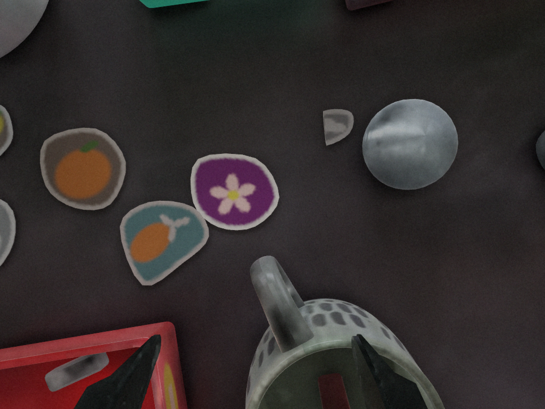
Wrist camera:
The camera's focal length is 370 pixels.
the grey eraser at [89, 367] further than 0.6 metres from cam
No.
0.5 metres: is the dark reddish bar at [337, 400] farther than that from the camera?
No.
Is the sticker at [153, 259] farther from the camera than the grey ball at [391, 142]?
Yes.
